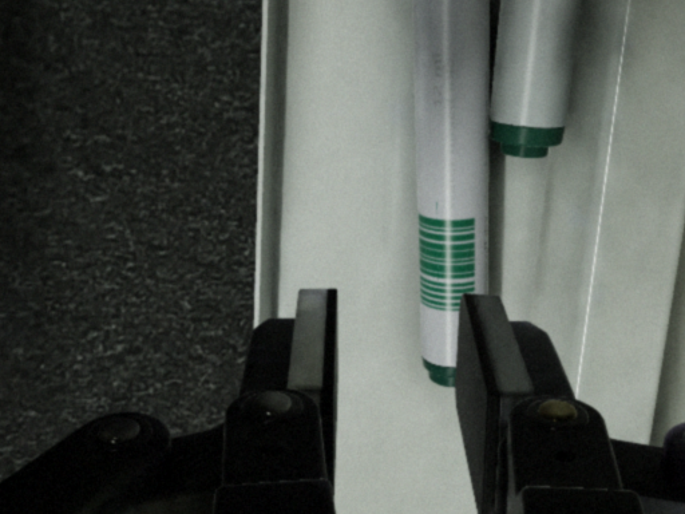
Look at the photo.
**Question:** Report the depth value at pixel (593,333).
**Answer:** 0.235 m

**Question:** Report the depth value at pixel (305,218).
**Answer:** 0.238 m

**Question:** Report the depth value at pixel (200,445).
**Answer:** 0.127 m

**Question:** Report the depth value at pixel (173,185).
**Answer:** 0.900 m

**Question:** Report the depth value at pixel (585,84).
**Answer:** 0.228 m

**Question:** Report the depth value at pixel (91,192).
**Answer:** 0.886 m

**Question:** Based on this photo, what's the distance between pixel (91,192) and pixel (305,218)?
**Answer:** 0.685 m

